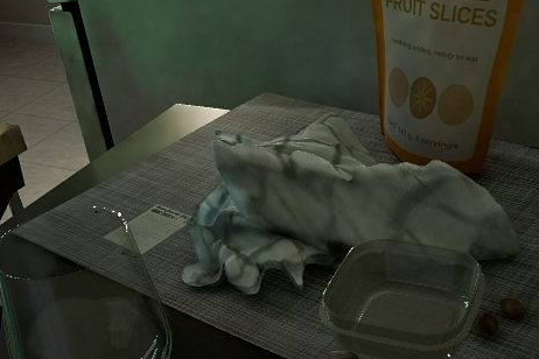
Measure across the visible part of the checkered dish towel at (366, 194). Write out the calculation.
True span ≈ 21.3 cm
Edge pixels: (185, 222), (471, 178)
Span in the image = √((471 − 185)² + (222 − 178)²) = 289 px
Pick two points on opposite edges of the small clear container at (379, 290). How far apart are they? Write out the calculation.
True span ≈ 9.1 cm
Edge pixels: (327, 285), (475, 316)
Span in the image = √((475 − 327)² + (316 − 285)²) = 151 px
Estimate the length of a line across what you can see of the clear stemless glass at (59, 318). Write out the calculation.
True span ≈ 8.1 cm
Edge pixels: (5, 332), (158, 294)
Span in the image = √((158 − 5)² + (332 − 294)²) = 158 px
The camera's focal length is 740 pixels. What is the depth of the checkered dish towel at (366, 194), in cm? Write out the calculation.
Distance = focal length × true span / span in the image = 740 × 21.3 / 289 = 54.5 cm
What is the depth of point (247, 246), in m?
0.513
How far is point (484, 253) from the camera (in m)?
0.513
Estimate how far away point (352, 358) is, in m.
0.438
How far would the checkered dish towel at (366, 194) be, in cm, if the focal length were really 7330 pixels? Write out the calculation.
Distance = focal length × true span / span in the image = 7330 × 21.3 / 289 = 540.2 cm
